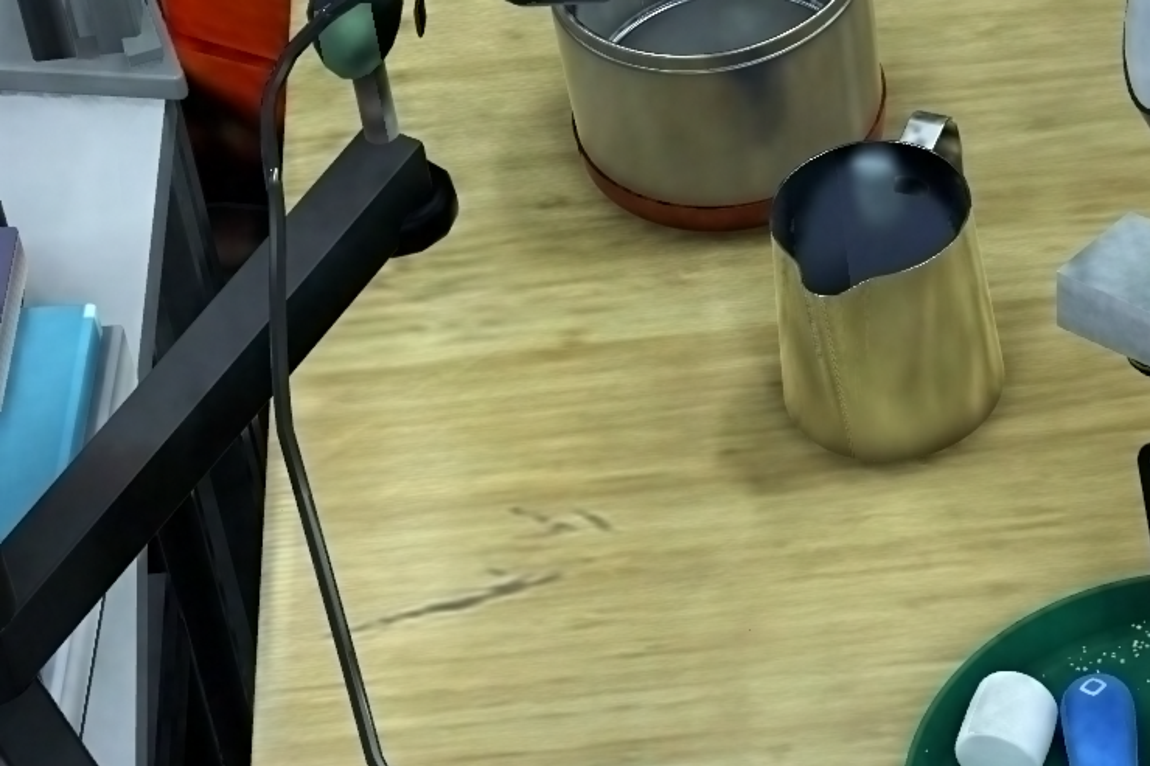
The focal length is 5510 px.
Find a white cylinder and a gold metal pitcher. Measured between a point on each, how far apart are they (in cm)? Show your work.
White cylinder: pixel (993, 720), depth ≈ 176.9 cm
Gold metal pitcher: pixel (914, 341), depth ≈ 186.5 cm
Difference across the image ≈ 12.6 cm
Depth difference = 186.5 − 176.9 = 9.6 cm
Distance = √(difference across the image² + depth difference²) = √(12.6² + 9.6²) = 15.8 cm
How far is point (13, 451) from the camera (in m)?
1.895
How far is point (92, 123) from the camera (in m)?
2.157
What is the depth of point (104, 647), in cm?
195.4
